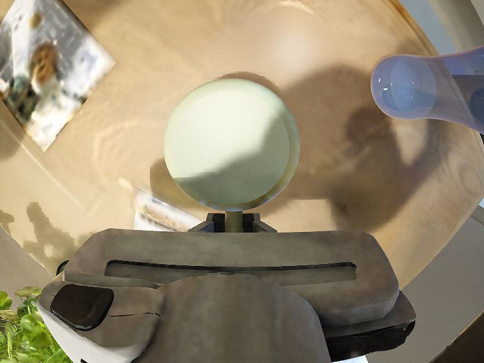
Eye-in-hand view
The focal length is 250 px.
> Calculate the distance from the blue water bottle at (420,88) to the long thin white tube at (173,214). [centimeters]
~28.0 centimeters
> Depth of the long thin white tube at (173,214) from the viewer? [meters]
~0.280 meters
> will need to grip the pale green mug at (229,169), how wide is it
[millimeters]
~96 millimeters
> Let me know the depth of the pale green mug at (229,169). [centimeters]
~17.8 centimeters
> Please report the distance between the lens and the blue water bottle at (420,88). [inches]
~6.4 inches
